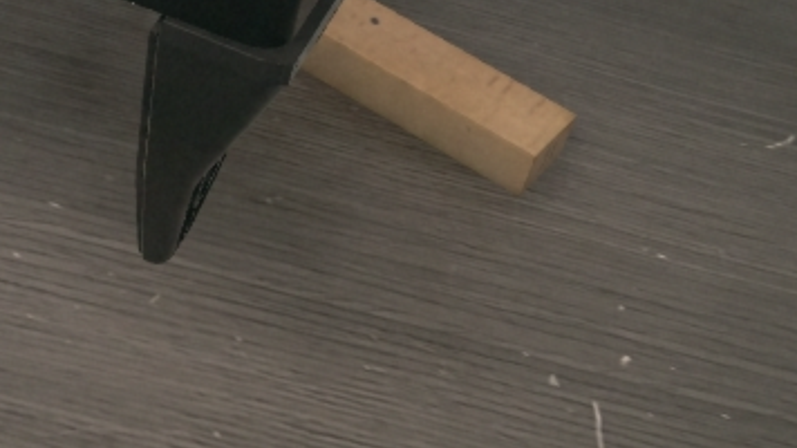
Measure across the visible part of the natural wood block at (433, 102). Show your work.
Real size ≈ 2.8 cm
Opposite edges: (414, 136), (464, 51)
Size in pixels = √((464 − 414)² + (136 − 51)²) = 99 px
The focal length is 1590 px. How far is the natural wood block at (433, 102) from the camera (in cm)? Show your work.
Distance = focal length × real size ÷ size in pixels = 1590 × 2.8 ÷ 99 = 45.0 cm
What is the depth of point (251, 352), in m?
0.36
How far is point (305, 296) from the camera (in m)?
0.38
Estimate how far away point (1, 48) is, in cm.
41.8
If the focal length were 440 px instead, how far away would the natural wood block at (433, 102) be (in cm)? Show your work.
Distance = focal length × real size ÷ size in pixels = 440 × 2.8 ÷ 99 = 12.4 cm
